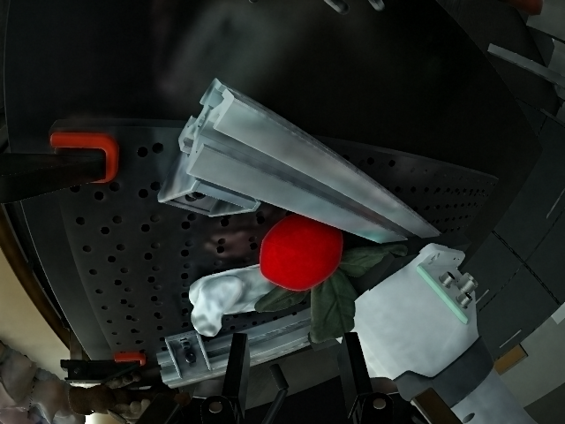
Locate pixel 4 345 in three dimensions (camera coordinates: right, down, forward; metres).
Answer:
(-0.368, 0.177, 0.194)

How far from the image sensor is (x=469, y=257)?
72.5 centimetres

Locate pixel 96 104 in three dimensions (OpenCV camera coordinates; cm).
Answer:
(-10.1, -5.8, 11.6)

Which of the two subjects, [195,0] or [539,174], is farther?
[539,174]

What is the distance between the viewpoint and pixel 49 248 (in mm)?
151

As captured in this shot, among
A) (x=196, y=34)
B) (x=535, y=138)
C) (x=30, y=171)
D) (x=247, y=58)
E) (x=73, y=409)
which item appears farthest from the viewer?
(x=535, y=138)

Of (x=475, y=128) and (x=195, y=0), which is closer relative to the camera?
(x=195, y=0)

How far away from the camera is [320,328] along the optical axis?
23.0cm

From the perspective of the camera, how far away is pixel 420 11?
15.1 centimetres

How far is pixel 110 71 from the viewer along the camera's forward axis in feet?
0.359

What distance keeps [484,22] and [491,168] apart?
1.481 meters

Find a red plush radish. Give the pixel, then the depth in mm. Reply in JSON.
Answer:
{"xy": [302, 267], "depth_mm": 182}

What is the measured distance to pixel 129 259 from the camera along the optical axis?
177 mm

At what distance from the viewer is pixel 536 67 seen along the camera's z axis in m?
0.917

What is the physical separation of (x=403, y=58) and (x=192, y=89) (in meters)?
0.159

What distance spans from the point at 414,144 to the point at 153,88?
0.775 ft

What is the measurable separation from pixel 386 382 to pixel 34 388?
1.520 feet

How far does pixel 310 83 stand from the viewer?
0.537ft
